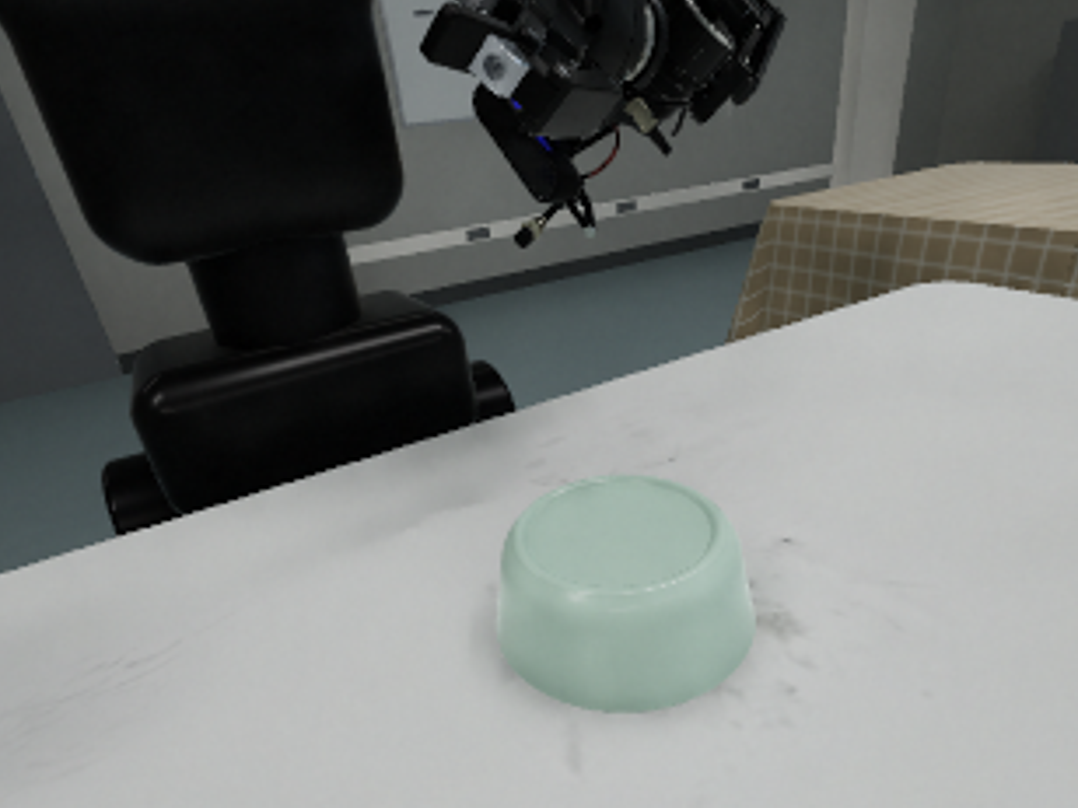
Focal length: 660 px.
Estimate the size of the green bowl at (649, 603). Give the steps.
True span ≈ 9.9 cm
Edge pixels: (501, 594), (748, 594)
Span in the image = 748 - 501 = 247 px
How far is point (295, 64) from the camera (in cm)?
43.8
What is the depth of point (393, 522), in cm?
39.0
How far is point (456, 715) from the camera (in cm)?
26.0
